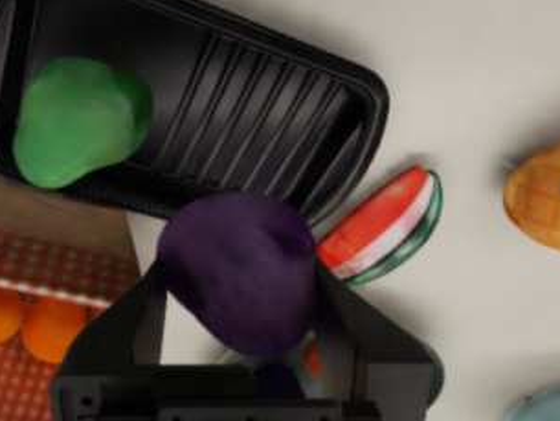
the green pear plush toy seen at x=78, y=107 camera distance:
21.7 cm
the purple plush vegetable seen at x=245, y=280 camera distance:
18.2 cm
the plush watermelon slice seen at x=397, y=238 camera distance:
35.7 cm
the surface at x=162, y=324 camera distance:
20.1 cm
